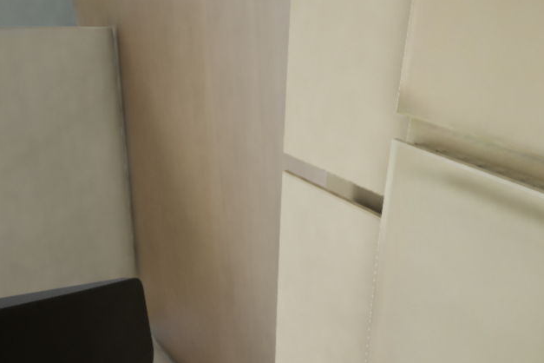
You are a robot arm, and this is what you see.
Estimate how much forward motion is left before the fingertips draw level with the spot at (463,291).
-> 0.5 inches
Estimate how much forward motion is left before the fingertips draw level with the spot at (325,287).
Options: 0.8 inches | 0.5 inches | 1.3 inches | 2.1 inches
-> 2.1 inches
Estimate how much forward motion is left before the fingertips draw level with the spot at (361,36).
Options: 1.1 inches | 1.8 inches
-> 1.8 inches
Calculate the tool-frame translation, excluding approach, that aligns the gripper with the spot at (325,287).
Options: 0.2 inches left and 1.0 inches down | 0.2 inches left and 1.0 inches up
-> 0.2 inches left and 1.0 inches down
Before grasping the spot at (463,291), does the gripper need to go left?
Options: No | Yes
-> No
